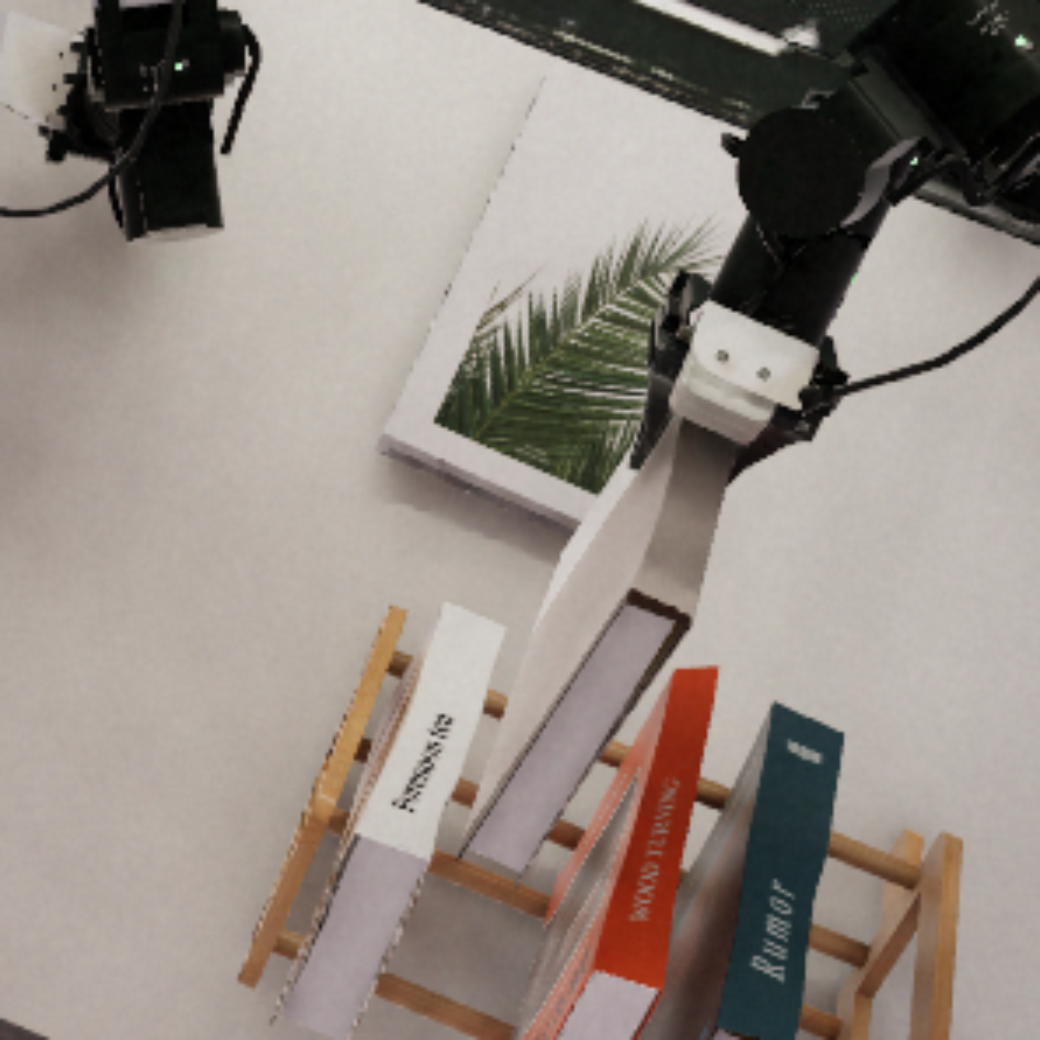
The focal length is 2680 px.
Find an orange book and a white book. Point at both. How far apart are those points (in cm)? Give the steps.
Orange book: pixel (639, 824), depth ~ 140.0 cm
White book: pixel (421, 733), depth ~ 144.5 cm
Offset in the image plane ~ 11.7 cm
Depth offset = 144.5 - 140.0 = 4.5 cm
Distance = sqrt(offset in the image plane**2 + depth offset**2) = sqrt(11.7**2 + 4.5**2) = 12.5 cm
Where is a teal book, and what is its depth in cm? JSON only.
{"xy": [719, 975], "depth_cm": 134.8}
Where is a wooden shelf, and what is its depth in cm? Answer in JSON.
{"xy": [908, 880], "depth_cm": 155.2}
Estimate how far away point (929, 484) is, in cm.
168.5
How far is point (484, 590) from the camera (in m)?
1.678
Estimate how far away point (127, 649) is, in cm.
167.5
